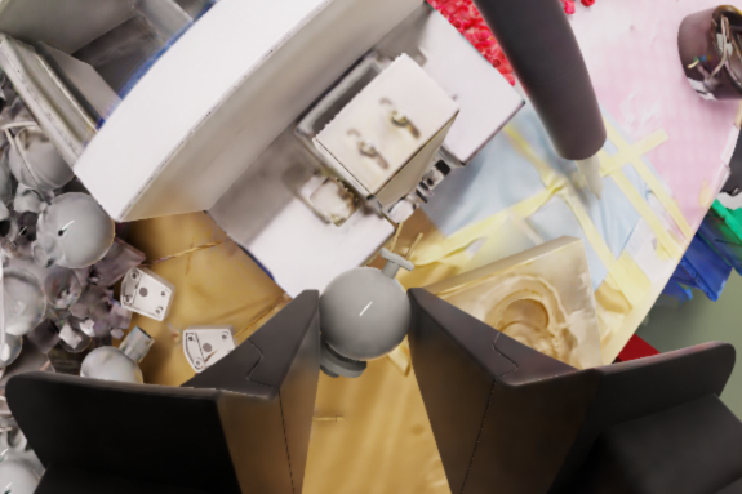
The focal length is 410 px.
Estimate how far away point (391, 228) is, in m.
0.153
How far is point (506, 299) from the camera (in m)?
0.207
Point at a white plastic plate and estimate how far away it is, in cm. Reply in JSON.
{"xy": [149, 286], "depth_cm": 22.0}
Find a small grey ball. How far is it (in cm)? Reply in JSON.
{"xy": [346, 306], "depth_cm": 9.4}
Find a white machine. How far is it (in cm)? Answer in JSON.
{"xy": [234, 21], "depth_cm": 7.9}
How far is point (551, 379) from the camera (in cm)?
4.4
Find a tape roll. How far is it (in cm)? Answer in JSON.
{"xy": [697, 30], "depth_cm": 19.7}
